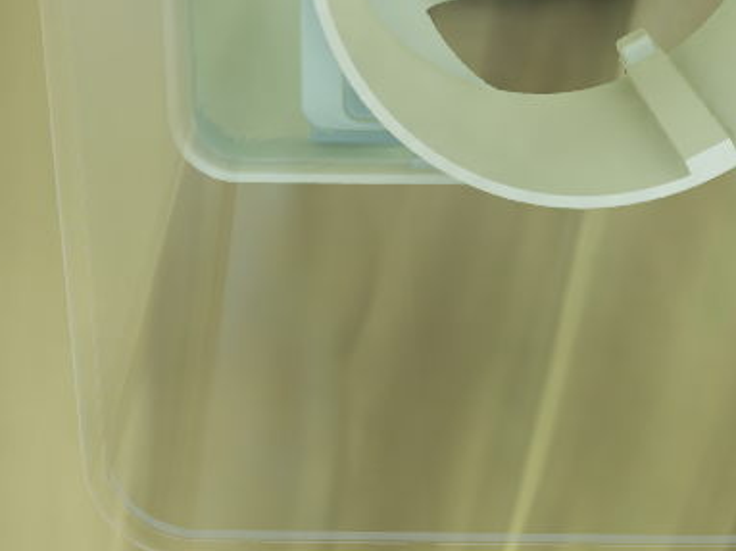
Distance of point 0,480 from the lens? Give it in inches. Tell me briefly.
Seen from the camera, point 0,480 lies at a depth of 19.0 in.
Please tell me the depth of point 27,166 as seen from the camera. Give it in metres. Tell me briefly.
The range from the camera to point 27,166 is 0.437 m.
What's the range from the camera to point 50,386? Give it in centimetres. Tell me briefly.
From where the picture was taken, point 50,386 is about 46.8 cm away.
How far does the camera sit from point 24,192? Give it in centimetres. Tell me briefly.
The range from the camera to point 24,192 is 44.1 cm.
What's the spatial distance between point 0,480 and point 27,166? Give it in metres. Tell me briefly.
The 3D distance between point 0,480 and point 27,166 comes to 0.121 m.
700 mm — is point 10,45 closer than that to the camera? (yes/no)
yes
